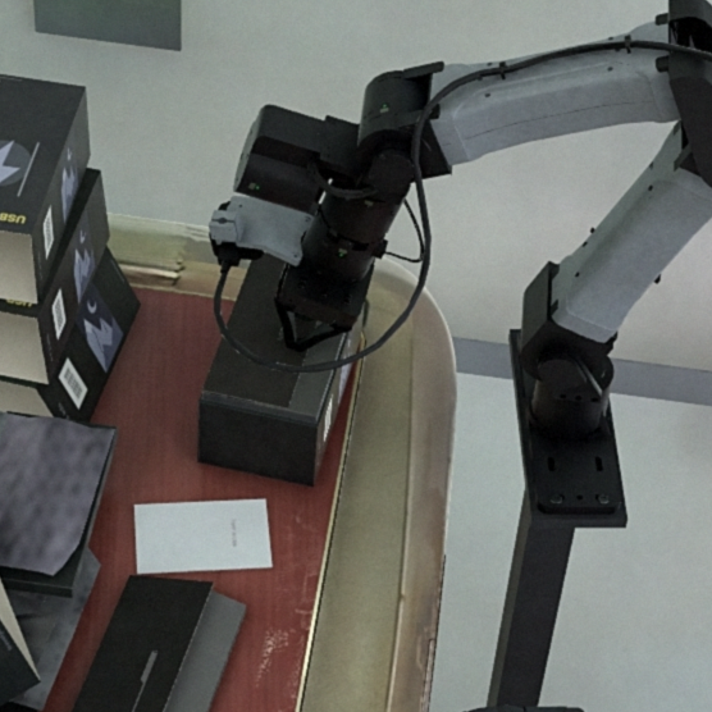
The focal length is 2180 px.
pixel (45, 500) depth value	5.6 feet.
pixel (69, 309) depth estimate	6.0 feet.
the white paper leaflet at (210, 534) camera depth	5.8 feet.
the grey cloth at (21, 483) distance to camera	5.6 feet.
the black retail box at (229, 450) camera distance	5.9 feet.
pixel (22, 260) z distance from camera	5.8 feet.
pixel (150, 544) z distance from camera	5.8 feet.
